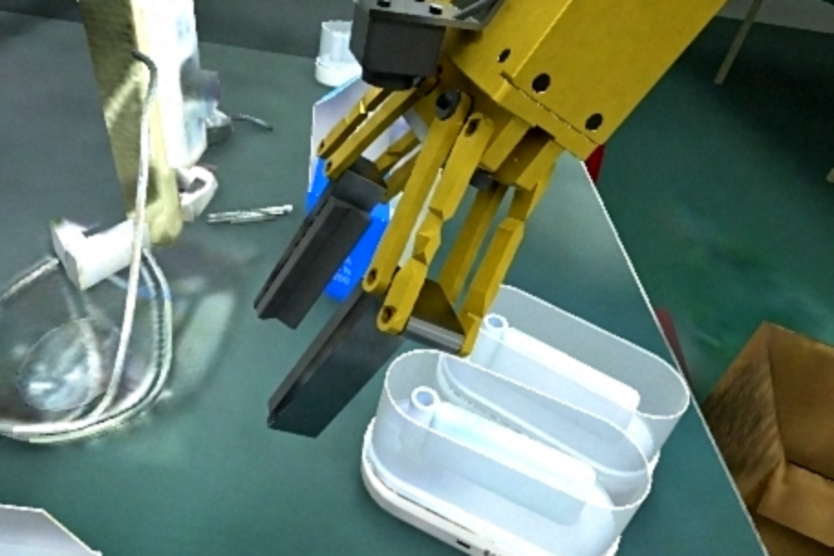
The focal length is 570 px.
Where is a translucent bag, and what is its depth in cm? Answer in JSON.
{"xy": [77, 355], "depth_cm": 47.5}
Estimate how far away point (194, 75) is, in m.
0.524
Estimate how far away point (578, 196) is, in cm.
81.6
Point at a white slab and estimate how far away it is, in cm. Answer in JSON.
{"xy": [180, 143], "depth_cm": 53.6}
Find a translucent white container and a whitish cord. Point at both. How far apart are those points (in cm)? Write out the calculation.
Translucent white container: at (500, 480), depth ≈ 34.3 cm
Whitish cord: at (55, 430), depth ≈ 40.7 cm
Offset in the image plane ≈ 30.0 cm
Depth offset = 40.7 − 34.3 = 6.4 cm
Straight-line distance = √(offset in the image plane² + depth offset²) = √(30.0² + 6.4²) = 30.7 cm
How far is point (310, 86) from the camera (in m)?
1.023
